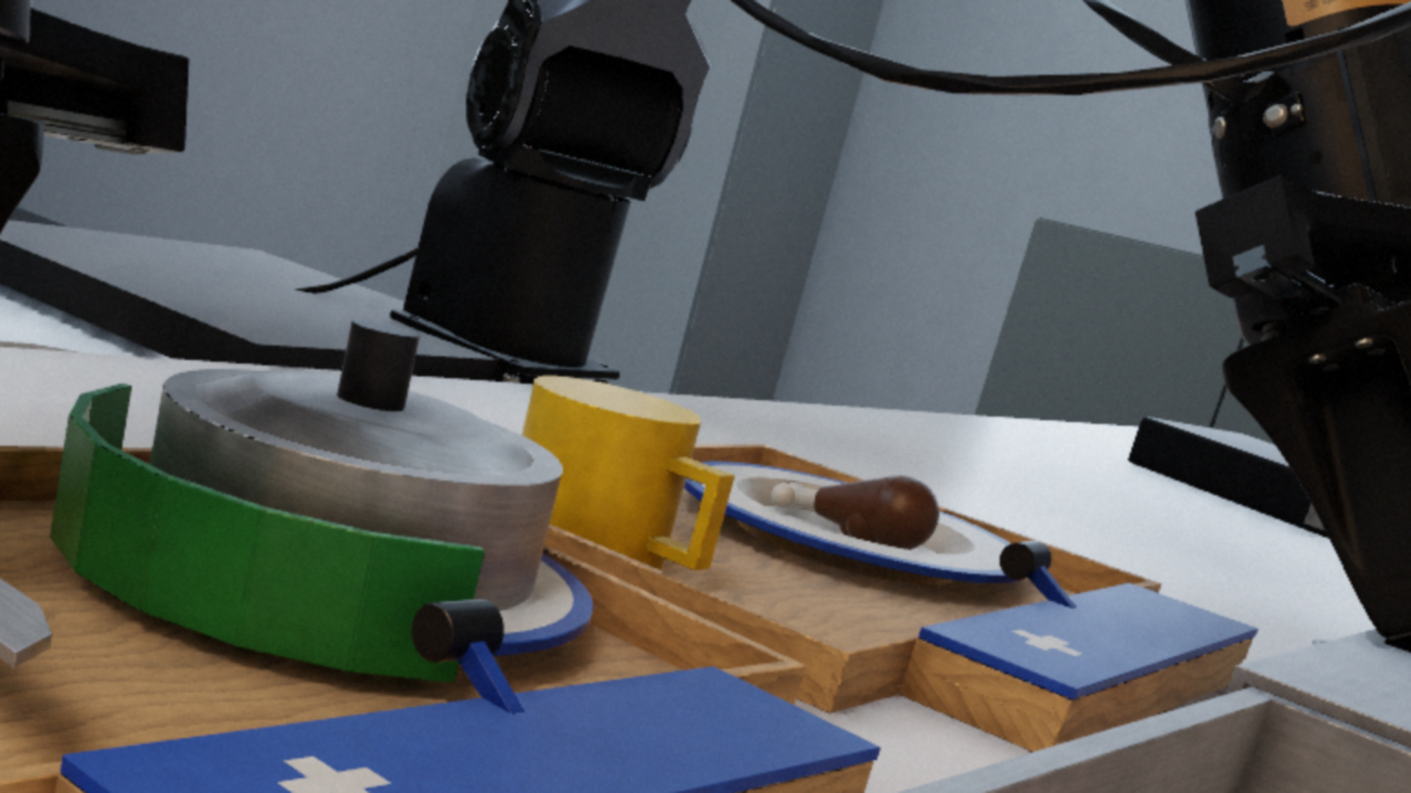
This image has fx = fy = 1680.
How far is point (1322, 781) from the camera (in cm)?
32.4
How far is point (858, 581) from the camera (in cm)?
54.2
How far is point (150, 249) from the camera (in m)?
0.896
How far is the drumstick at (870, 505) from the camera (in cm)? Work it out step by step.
Actual size ~ 6.0 cm
Opposite edges: (775, 486), (939, 519)
Size in pixels = sqrt((939 - 775)**2 + (519 - 486)**2) = 167 px
Distance from the camera = focal length * actual size / size in pixels = 1680 * 6.0 / 167 = 60.4 cm
